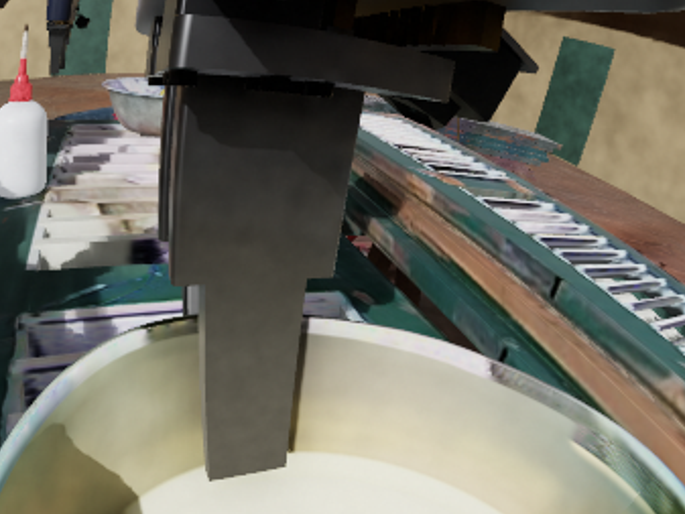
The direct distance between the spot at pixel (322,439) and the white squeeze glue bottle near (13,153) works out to 40.5 cm.
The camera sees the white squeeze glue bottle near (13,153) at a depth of 36.4 cm.
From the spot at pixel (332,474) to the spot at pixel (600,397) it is 41.9 cm.
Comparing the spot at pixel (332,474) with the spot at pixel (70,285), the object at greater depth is the spot at pixel (70,285).
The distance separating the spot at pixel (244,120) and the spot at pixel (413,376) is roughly 7.3 cm.
